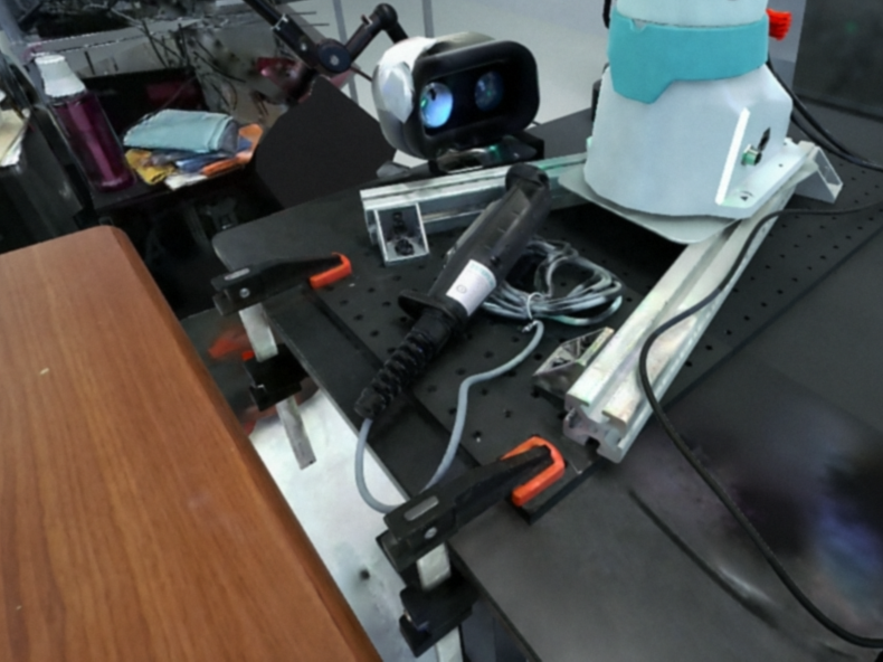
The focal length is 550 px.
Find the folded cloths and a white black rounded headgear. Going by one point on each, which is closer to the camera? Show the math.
Folded cloths: at (191, 152), depth ≈ 124.7 cm
White black rounded headgear: at (435, 102), depth ≈ 53.0 cm
Compare the depths: 53.0 < 124.7
Closer: white black rounded headgear
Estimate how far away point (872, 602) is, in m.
0.279
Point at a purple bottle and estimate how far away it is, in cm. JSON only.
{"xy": [105, 164], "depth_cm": 114.7}
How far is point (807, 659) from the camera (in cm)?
26.0
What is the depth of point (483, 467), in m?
0.294
